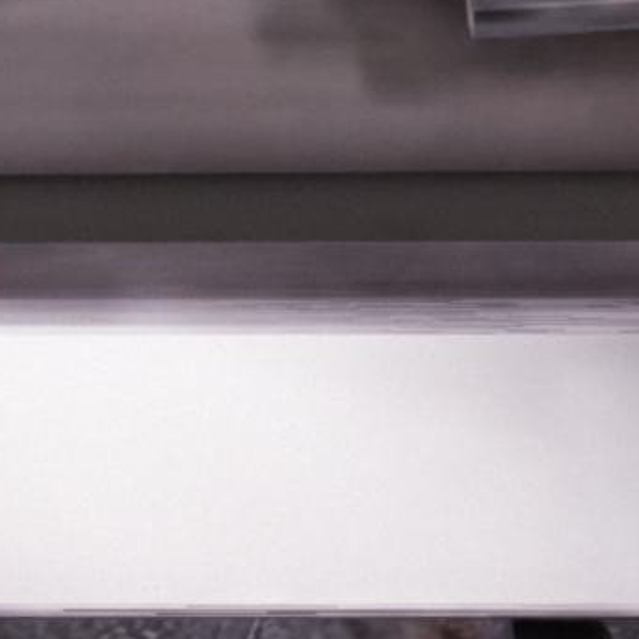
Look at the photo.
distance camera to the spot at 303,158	13 centimeters
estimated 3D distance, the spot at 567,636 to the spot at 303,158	4 centimeters
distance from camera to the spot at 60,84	13 centimeters
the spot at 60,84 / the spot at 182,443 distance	6 centimeters
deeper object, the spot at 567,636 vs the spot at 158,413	the spot at 567,636
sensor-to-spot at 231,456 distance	8 centimeters
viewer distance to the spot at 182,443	8 centimeters
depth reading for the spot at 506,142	13 centimeters
